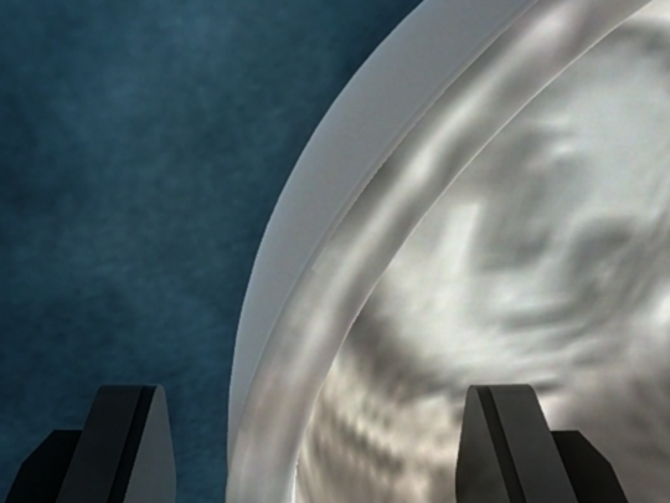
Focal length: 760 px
> Distance of pixel 336,9 relative to pixel 158,468? Use meters.
0.064
> how far away is pixel 292,157 from pixel 210,457
Use meters.
0.062
> Less than 0.05 metres between the lens and pixel 336,9? (yes/no)
No.
> Depth reading at pixel 137,34? Use meters.
0.095
> Tell me how far it is between pixel 60,456 and pixel 41,375. Use meters.
0.038
> Which sits closer to the camera, pixel 210,457 or pixel 41,375, in this frame?
pixel 41,375
